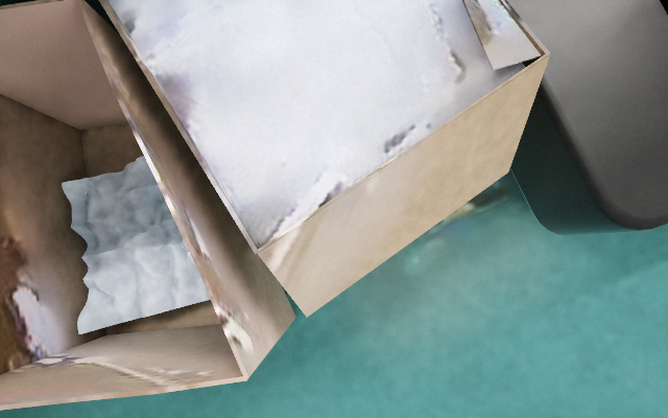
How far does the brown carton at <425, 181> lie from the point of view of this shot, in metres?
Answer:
0.559 m
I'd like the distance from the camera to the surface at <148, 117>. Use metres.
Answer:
0.585 m
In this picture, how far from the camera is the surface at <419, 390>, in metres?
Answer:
0.911 m
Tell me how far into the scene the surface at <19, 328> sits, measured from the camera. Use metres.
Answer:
0.699 m
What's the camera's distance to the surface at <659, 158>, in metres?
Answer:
0.627 m
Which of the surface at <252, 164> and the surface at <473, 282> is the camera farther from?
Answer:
the surface at <473, 282>
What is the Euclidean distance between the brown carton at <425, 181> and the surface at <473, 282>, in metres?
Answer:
0.451 m
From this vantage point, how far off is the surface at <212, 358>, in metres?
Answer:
0.599 m
